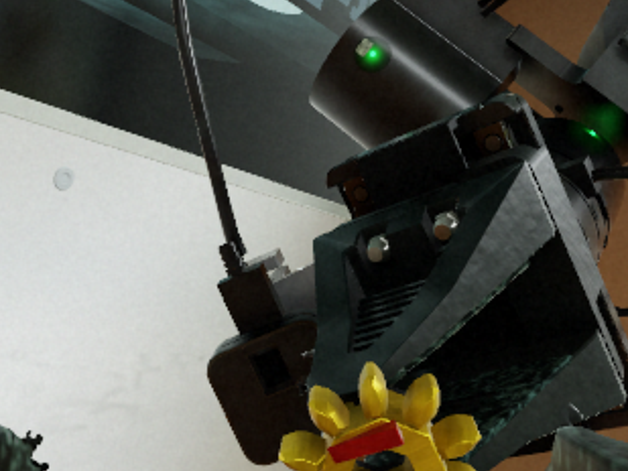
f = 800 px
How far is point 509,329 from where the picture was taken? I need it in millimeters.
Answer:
Close to 228 millimeters.
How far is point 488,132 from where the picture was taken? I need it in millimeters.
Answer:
Close to 220 millimeters.
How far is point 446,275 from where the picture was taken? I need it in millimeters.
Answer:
Close to 182 millimeters.
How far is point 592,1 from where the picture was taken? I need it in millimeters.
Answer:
Close to 1026 millimeters.
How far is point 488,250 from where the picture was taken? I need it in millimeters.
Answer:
Close to 186 millimeters.
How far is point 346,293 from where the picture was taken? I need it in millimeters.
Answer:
Close to 201 millimeters.
